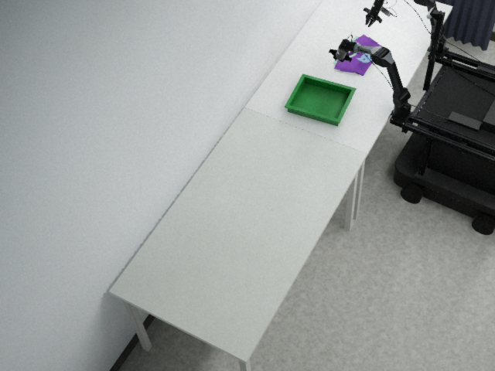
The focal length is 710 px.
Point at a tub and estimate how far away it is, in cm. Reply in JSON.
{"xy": [323, 93], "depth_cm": 431.2}
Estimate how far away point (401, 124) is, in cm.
414.6
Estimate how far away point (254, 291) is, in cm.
355.6
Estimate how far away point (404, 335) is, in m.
4.164
